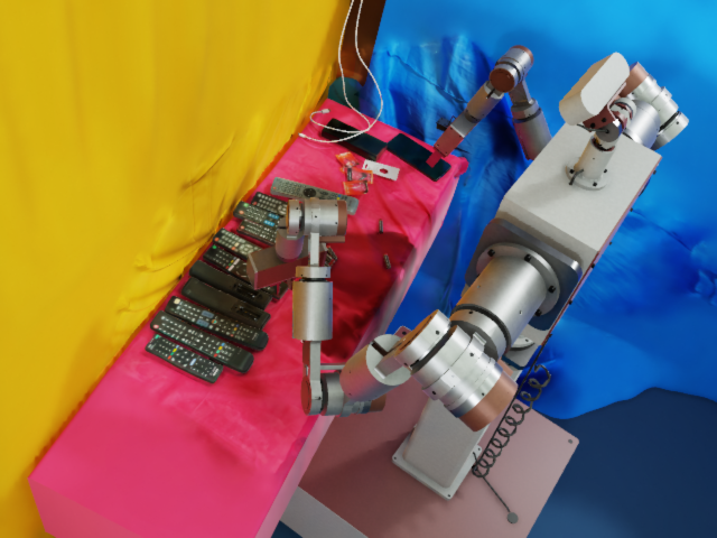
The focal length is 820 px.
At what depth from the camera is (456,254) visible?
2.603 m

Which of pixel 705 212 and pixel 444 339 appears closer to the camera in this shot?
pixel 444 339

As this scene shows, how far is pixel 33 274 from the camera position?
123.5 cm

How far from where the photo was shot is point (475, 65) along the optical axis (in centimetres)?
207.3

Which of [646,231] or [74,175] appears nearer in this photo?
[74,175]

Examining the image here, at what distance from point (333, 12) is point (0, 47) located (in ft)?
4.028

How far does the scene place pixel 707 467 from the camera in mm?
2595

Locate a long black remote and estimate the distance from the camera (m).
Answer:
(234,361), 1.667 m

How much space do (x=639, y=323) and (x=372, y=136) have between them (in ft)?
3.633

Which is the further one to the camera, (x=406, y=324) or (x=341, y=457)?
(x=406, y=324)

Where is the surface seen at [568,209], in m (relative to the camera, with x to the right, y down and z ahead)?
(0.325, -0.093, 1.274)

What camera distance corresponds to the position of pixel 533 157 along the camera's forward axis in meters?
1.926

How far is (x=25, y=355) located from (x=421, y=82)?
1.253 m

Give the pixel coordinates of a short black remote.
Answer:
(196, 364)

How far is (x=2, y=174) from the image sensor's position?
1.054 m

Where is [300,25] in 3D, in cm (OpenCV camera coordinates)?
(-13.3, -56.0, 189.3)

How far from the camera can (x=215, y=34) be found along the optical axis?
146.5 centimetres

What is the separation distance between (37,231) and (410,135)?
127.9 centimetres

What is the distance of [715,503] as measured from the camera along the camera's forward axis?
2.519m
